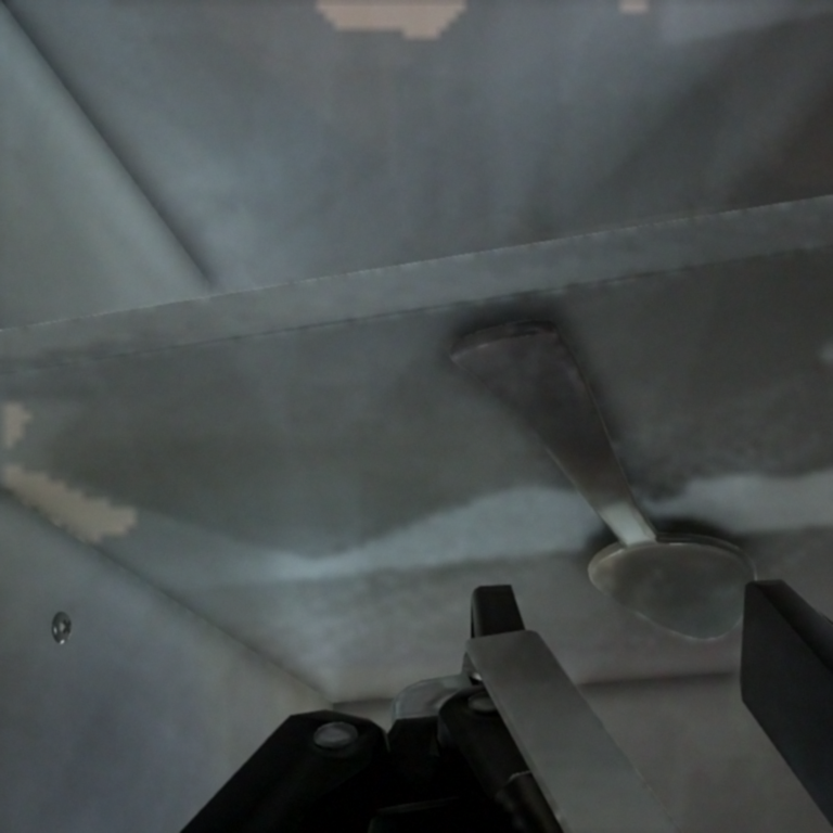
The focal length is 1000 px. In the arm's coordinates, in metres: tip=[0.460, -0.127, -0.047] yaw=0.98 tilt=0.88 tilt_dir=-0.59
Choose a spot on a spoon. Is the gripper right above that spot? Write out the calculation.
Spoon: pixel (541, 379)
Where the gripper would land: (604, 436)
Offset right in the picture ≈ -0.014 m
Offset up in the picture ≈ 0.019 m
Picture right, in the arm's axes = (cos(yaw), sin(yaw)) = (cos(0.98), sin(0.98)) = (0.557, 0.830)
Picture up, in the arm's axes = (-sin(yaw), cos(yaw)) = (-0.830, 0.557)
Move = offset right × picture right + offset up × picture up = -0.014 × (0.557, 0.830) + 0.019 × (-0.830, 0.557) = (-0.024, -0.001) m
Target = tip + move = (0.460, -0.127) + (-0.024, -0.001) = (0.436, -0.128) m
Distance to move = √((-0.024)² + (-0.001)²) = 0.024 m
Lined up (within 0.02 m)? 0.024 ≥ 0.02, so no
